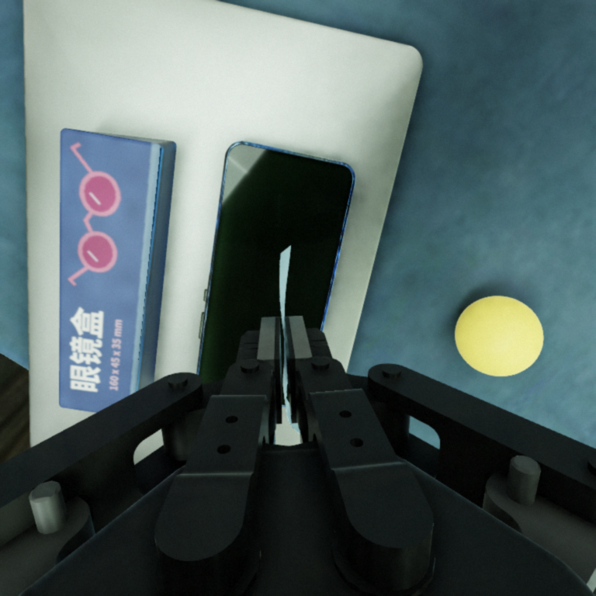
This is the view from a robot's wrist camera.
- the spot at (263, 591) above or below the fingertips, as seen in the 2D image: below
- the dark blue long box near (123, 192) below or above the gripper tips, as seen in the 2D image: above
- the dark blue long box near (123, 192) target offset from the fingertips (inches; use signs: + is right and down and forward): [-3.0, -1.9, 3.2]
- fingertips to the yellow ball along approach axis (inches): 3.2
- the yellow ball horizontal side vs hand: right
